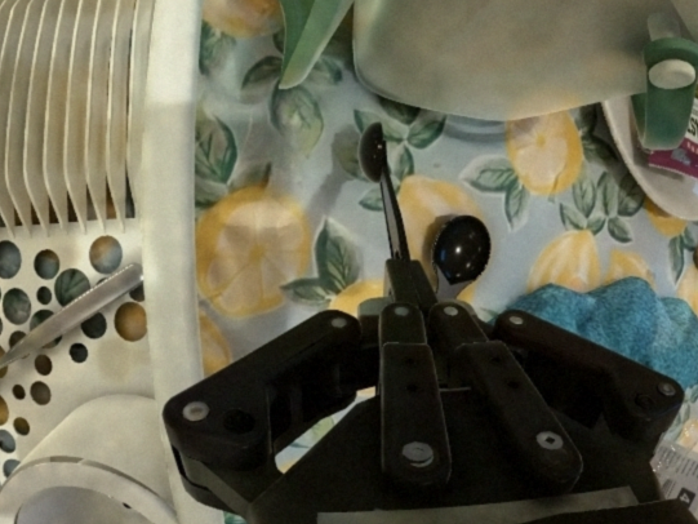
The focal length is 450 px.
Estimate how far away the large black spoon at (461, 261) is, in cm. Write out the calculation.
Actual size ≈ 5.0 cm
Opposite edges: (461, 215), (461, 291)
Size in the image = 291 - 215 = 76 px
Depth = focal length · actual size / size in the image = 450 · 5.0 / 76 = 29.6 cm
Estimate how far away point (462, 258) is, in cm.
29.5
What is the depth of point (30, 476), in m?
0.161
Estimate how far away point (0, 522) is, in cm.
15.6
